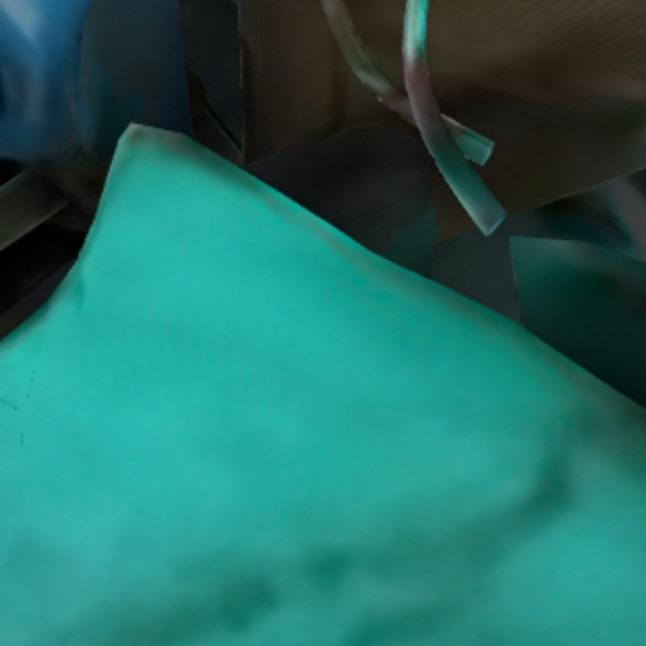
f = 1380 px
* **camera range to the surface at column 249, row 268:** 0.143 meters
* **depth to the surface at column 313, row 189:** 0.248 meters
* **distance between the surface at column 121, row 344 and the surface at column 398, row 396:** 0.029 meters
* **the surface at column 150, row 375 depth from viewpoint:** 0.144 meters
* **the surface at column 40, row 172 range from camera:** 0.288 meters
